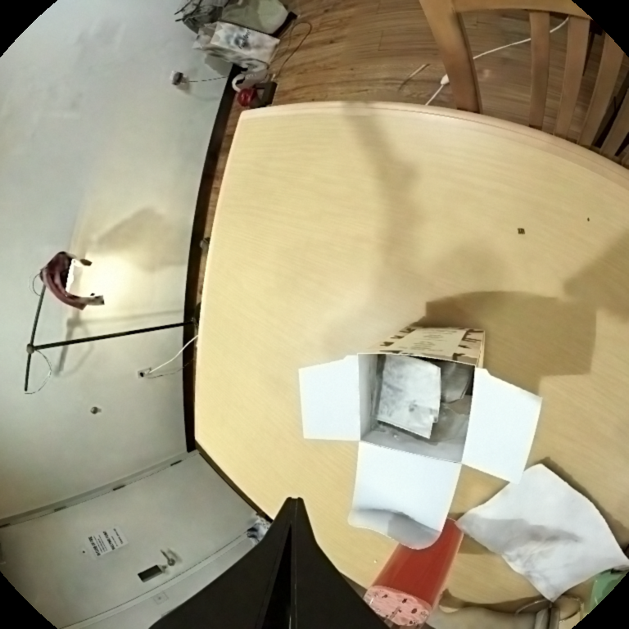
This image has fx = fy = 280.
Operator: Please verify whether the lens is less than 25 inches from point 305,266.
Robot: yes
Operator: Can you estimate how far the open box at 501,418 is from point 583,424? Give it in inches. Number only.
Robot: 6.4
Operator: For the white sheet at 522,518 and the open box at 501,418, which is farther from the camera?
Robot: white sheet
